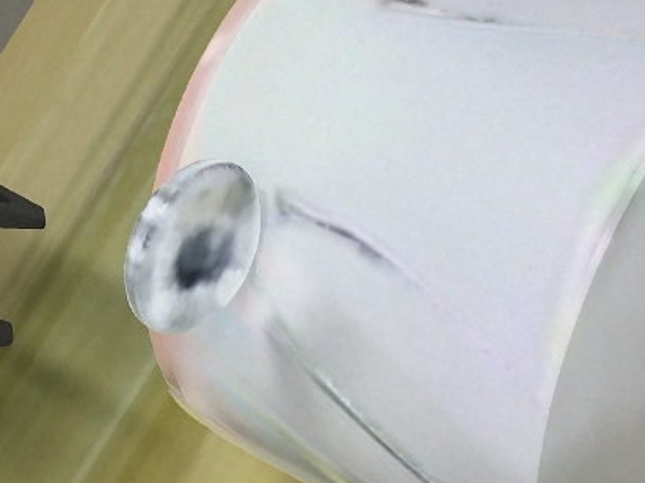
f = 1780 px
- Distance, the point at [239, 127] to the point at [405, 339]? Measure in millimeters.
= 97
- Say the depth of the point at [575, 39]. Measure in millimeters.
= 563
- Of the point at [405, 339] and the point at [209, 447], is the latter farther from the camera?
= yes
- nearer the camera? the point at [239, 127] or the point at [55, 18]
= point at [239, 127]
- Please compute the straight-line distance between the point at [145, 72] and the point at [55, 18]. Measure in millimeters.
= 78
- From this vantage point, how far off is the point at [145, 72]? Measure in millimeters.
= 952
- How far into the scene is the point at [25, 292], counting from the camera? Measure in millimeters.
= 937
